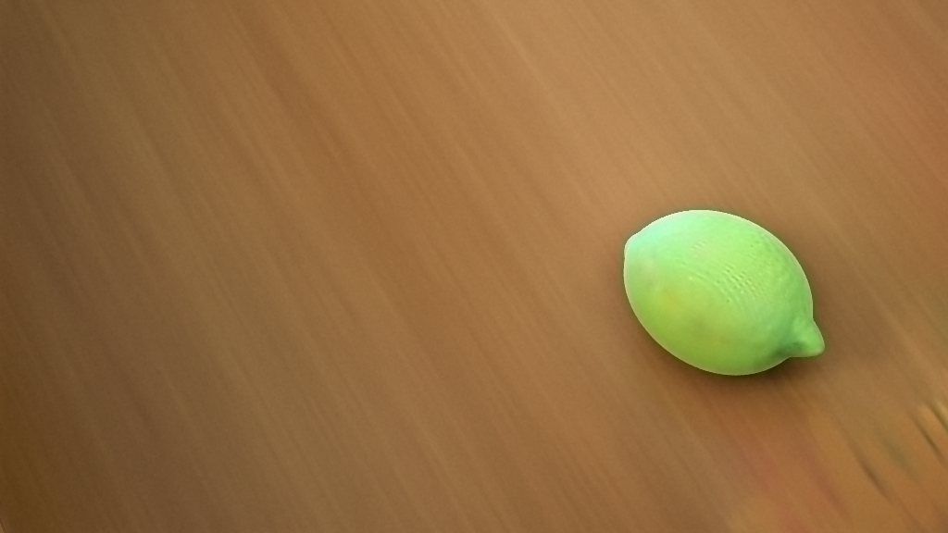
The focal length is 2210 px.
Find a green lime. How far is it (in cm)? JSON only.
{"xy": [739, 289], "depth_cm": 63.7}
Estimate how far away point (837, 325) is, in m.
0.677
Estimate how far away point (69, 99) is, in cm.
75.5
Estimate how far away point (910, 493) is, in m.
0.646
